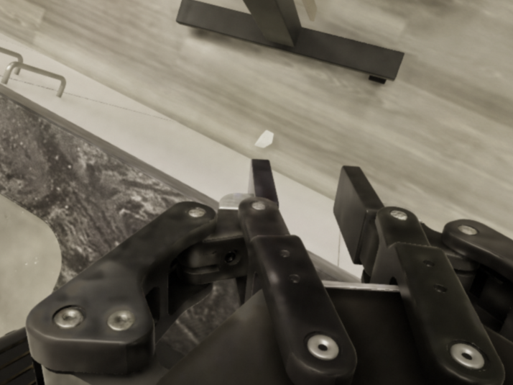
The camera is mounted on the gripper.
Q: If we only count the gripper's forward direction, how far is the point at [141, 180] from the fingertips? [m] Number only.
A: 0.172
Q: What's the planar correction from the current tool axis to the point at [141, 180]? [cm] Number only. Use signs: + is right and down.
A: [-10.8, 8.0]
